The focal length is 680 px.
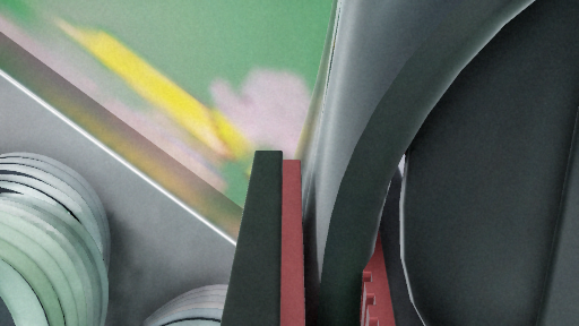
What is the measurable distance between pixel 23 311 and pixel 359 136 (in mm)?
126

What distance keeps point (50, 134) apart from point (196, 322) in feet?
0.277

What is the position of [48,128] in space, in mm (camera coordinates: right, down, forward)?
(-85, -12, 238)

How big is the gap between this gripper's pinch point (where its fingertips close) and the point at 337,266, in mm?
29

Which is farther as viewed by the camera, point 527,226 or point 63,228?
point 63,228

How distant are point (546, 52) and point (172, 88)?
19.5 cm

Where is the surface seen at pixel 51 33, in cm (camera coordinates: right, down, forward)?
(-8.8, -4.8, 25.2)

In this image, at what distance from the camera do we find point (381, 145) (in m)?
0.074

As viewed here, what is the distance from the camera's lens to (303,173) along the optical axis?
0.459 feet

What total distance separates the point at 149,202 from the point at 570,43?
19.1 centimetres

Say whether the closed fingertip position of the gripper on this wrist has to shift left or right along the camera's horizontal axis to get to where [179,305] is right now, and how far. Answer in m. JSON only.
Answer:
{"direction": "left", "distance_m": 0.044}

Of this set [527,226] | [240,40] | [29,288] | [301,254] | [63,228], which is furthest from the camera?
[240,40]

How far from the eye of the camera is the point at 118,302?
257mm

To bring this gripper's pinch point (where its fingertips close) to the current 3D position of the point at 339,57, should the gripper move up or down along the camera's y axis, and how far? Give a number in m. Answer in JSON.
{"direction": "up", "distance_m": 0.024}

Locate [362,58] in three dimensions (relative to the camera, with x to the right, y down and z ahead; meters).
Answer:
(0.008, -0.012, 0.077)

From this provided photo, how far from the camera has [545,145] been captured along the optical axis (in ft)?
0.223

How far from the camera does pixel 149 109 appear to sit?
255 mm

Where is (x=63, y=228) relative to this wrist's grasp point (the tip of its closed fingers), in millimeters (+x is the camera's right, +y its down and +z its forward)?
(-73, 10, 86)

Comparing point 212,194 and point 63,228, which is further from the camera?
point 212,194

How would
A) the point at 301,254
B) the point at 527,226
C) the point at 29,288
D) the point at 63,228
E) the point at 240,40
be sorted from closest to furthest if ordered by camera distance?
1. the point at 527,226
2. the point at 301,254
3. the point at 29,288
4. the point at 63,228
5. the point at 240,40

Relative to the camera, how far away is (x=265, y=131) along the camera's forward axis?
25.1 centimetres

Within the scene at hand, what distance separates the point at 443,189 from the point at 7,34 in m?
0.225

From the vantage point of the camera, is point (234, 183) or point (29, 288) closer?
point (29, 288)

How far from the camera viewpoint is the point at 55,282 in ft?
0.593

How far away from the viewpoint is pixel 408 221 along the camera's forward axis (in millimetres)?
76

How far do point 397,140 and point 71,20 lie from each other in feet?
0.670

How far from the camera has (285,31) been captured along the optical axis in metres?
0.238
